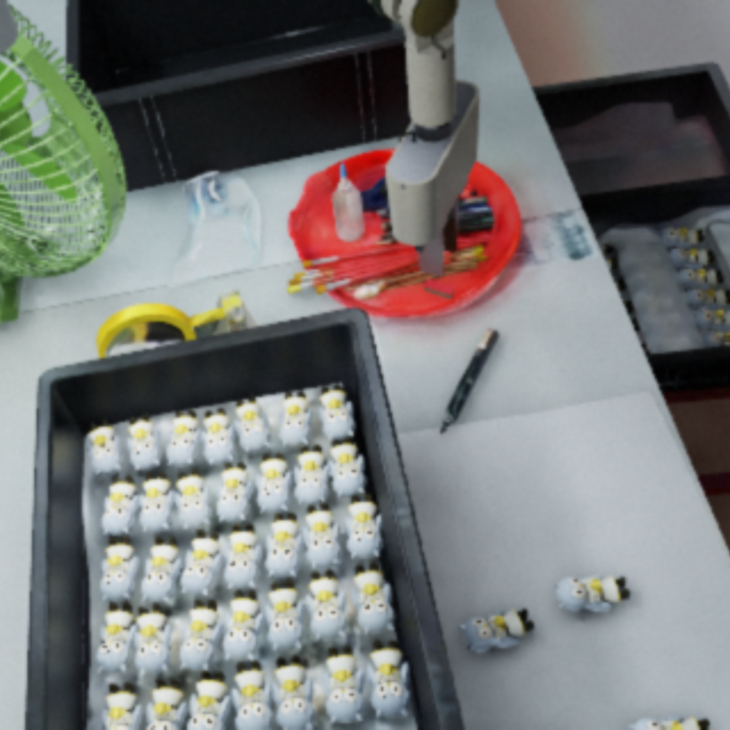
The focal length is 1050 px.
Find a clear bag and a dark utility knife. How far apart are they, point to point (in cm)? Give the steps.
Clear bag: at (222, 224), depth ≈ 130.5 cm
Dark utility knife: at (491, 336), depth ≈ 112.2 cm
Difference across the image ≈ 31.9 cm
Depth difference = 130.5 − 112.2 = 18.3 cm
Straight-line distance = √(difference across the image² + depth difference²) = √(31.9² + 18.3²) = 36.8 cm
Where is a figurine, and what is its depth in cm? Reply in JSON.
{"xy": [322, 541], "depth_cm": 88.4}
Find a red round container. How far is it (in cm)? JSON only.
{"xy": [484, 185], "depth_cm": 125.5}
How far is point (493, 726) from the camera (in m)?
0.880
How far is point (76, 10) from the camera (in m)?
1.385
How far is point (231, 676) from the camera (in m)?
0.856
